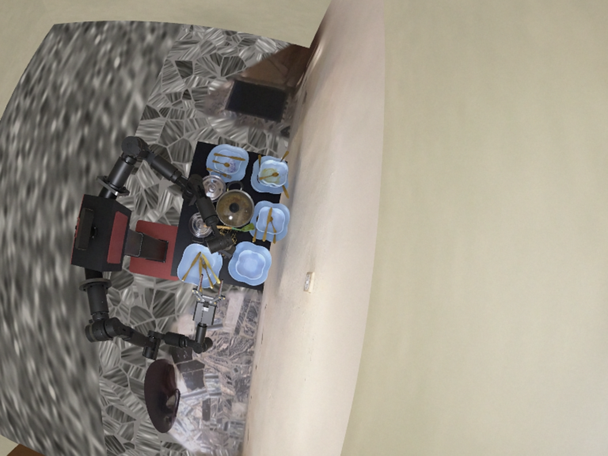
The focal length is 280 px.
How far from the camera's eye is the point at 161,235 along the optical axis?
88.57 inches

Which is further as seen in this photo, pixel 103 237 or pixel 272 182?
pixel 272 182

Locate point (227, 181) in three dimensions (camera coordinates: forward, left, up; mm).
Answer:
(1745, 488, 296)

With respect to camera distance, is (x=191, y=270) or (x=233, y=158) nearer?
(x=191, y=270)

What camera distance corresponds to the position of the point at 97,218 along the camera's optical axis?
98.4 cm

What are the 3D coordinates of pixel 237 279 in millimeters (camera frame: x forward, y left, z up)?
(1681, 410, -313)

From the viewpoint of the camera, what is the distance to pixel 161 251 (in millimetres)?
2083

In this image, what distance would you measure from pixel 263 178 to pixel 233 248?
0.644 meters

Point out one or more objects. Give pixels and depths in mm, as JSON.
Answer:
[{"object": "blue bowl", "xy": [276, 222], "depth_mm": 1805}, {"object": "blue plate", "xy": [215, 259], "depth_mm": 1674}]

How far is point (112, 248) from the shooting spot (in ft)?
3.489

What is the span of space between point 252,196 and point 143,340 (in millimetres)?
1089

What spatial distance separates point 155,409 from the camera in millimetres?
1916

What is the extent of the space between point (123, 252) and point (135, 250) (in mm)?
249

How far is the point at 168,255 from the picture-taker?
2.245 metres

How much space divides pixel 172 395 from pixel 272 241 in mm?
1705

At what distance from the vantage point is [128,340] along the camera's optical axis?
3.411ft

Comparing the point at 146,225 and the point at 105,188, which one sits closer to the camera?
the point at 105,188

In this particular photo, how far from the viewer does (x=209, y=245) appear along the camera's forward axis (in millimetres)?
1119
